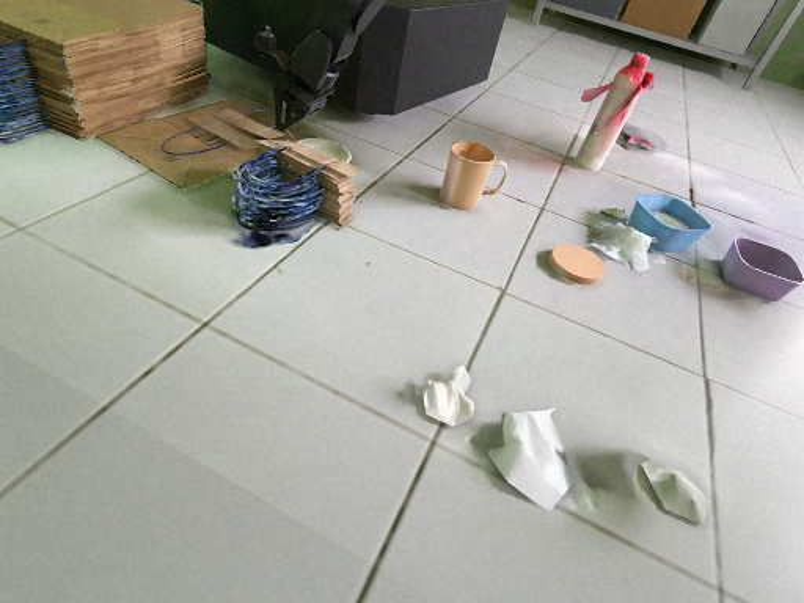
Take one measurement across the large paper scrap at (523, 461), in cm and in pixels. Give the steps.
Physical size ≈ 7.8 cm
Edge pixels: (497, 468), (565, 452)
Apparent size = √((565 - 497)² + (468 - 452)²) = 70 px
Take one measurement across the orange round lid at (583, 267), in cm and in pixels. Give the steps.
Physical size ≈ 9.0 cm
Edge pixels: (552, 252), (602, 277)
Apparent size = √((602 - 552)² + (277 - 252)²) = 56 px
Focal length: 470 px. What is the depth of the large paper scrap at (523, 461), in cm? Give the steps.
Distance from the camera = focal length · physical size / apparent size = 470 · 7.8 / 70 = 52.4 cm
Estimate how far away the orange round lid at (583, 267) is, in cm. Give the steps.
Distance from the camera = focal length · physical size / apparent size = 470 · 9.0 / 56 = 75.5 cm
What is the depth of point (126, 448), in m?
0.446
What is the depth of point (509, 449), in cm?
50.0
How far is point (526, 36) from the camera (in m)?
2.101
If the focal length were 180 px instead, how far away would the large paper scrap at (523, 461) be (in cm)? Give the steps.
Distance from the camera = focal length · physical size / apparent size = 180 · 7.8 / 70 = 20.1 cm
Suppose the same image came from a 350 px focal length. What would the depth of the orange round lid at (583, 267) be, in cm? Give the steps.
Distance from the camera = focal length · physical size / apparent size = 350 · 9.0 / 56 = 56.2 cm
